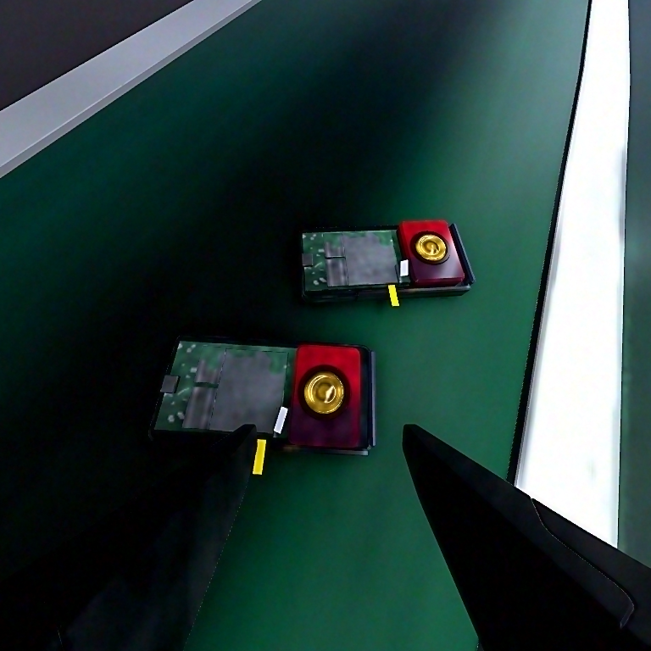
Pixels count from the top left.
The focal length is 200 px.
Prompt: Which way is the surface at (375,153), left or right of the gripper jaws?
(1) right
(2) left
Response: 1

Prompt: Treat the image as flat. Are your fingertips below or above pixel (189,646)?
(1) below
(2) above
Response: 2

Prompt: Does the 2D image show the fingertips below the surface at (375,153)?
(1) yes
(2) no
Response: 1

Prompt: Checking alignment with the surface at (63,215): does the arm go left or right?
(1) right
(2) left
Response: 2

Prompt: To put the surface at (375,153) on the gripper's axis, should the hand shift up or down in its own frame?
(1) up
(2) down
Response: 1

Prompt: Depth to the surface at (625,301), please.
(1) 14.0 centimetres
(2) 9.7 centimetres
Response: 1

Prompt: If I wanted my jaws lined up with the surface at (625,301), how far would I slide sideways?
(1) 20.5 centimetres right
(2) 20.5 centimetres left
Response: 1

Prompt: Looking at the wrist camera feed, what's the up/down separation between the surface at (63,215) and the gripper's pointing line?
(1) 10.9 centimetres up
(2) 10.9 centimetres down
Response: 1

